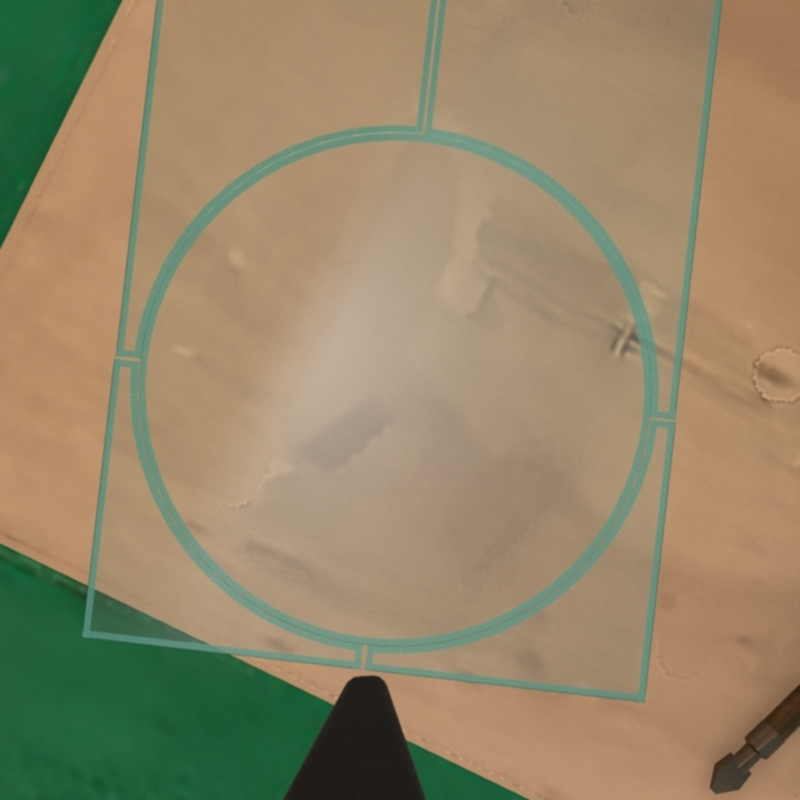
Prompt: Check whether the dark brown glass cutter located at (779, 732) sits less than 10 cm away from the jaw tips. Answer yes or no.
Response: no

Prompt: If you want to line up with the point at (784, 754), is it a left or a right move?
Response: right

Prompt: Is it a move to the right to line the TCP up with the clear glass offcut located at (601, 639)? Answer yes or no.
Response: yes

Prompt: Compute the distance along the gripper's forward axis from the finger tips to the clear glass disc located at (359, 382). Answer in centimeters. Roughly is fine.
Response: 18 cm

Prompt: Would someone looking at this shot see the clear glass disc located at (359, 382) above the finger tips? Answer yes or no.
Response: yes

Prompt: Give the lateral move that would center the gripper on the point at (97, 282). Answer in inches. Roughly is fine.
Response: left 4 in

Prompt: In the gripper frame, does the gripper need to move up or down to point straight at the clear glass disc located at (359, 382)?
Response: down

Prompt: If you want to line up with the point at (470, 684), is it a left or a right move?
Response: right

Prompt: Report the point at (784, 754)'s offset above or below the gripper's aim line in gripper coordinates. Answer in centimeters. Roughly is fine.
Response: down 15 cm

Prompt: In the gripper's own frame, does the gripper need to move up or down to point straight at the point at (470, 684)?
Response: down

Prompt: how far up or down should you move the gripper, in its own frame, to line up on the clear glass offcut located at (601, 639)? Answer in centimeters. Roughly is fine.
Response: down 11 cm

